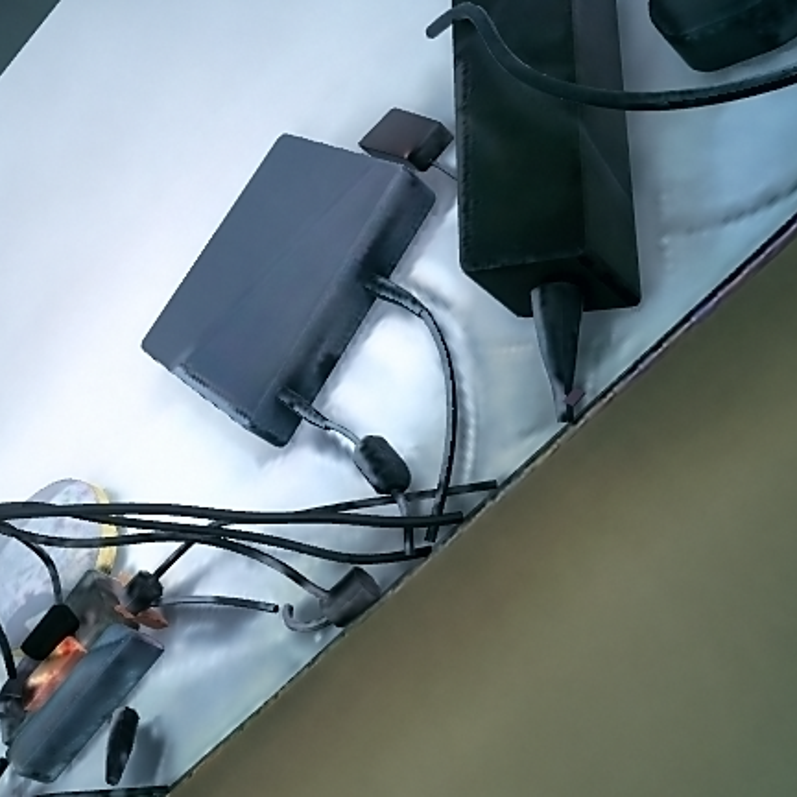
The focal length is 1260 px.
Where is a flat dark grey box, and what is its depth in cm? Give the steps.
Pixel: (333, 222)
Edges: (208, 402), (371, 156)
Size in pixels = √((371 - 208)² + (402 - 156)²) = 295 px
Physical size ≈ 14.7 cm
Distance = focal length × physical size / size in pixels = 1260 × 14.7 / 295 = 62.8 cm
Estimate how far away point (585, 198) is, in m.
0.493
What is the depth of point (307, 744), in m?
0.517
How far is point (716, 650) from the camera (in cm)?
40.9
